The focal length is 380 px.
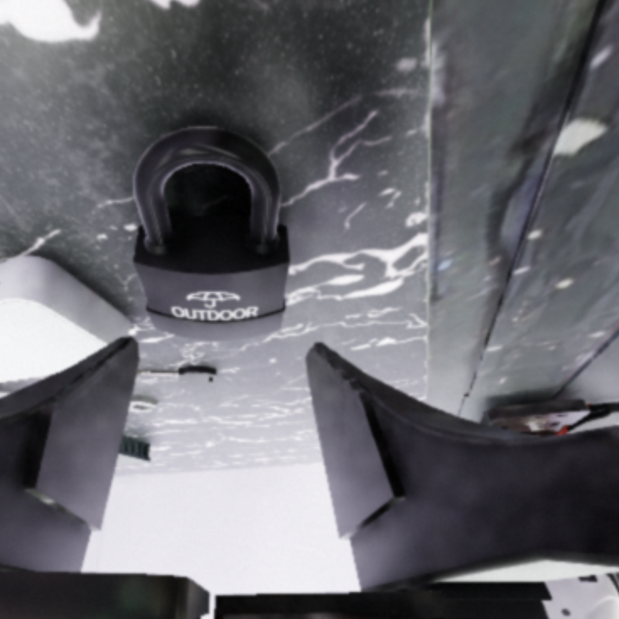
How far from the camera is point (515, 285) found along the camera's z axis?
21.2cm

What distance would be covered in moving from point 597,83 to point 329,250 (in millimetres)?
87

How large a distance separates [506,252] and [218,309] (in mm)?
131

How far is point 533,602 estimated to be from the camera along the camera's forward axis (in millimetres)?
78

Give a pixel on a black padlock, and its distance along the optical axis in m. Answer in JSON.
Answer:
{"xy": [240, 272], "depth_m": 0.120}

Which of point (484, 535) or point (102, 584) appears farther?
point (484, 535)

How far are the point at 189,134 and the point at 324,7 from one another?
0.130 ft

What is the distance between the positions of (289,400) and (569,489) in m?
0.31

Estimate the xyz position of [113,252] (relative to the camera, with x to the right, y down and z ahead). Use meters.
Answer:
(-0.084, -0.023, 0.142)

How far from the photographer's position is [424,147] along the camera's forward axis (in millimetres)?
124

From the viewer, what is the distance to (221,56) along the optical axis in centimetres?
8.9

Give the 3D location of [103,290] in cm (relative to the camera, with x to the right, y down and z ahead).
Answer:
(-10.2, -0.9, 16.4)

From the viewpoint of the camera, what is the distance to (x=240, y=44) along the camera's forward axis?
0.289 ft

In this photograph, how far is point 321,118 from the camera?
10.9 centimetres

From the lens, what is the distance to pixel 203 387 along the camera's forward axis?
0.29 metres

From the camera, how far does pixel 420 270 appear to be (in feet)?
0.60
